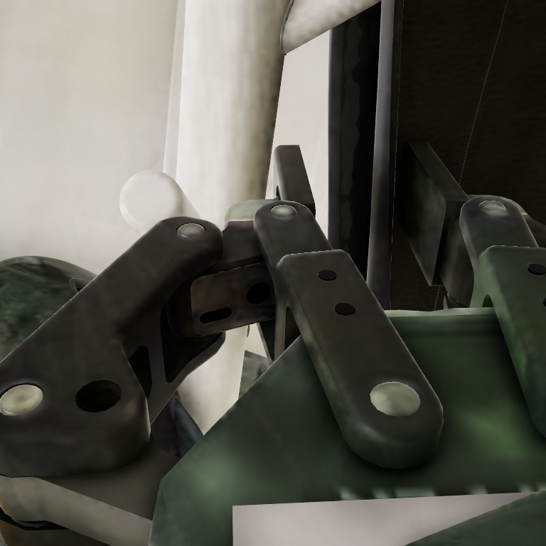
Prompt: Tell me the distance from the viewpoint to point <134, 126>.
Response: 62.3 in

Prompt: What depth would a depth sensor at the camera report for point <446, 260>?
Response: 5.4 in

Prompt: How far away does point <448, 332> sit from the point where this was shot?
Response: 3.8 in

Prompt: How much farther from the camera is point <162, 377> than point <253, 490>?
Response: 1.6 in

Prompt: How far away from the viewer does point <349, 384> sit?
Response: 3.0 in

